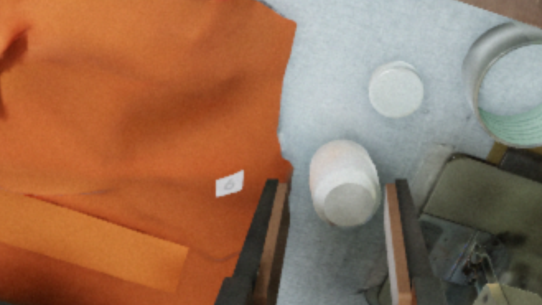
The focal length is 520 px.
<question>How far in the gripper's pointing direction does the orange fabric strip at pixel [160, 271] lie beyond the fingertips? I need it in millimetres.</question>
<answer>223</answer>
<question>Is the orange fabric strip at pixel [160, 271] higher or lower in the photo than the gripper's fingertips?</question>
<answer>lower</answer>
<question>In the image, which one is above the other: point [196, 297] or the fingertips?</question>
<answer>the fingertips</answer>
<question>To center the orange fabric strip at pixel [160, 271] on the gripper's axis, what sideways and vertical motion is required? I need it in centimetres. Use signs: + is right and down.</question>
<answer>(-16.3, 23.2)</answer>
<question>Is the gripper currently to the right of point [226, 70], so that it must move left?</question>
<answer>yes</answer>
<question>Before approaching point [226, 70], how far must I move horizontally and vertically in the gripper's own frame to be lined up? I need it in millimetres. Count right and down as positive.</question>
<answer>(-83, 35)</answer>
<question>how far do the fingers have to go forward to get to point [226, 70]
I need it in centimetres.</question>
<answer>20.6</answer>
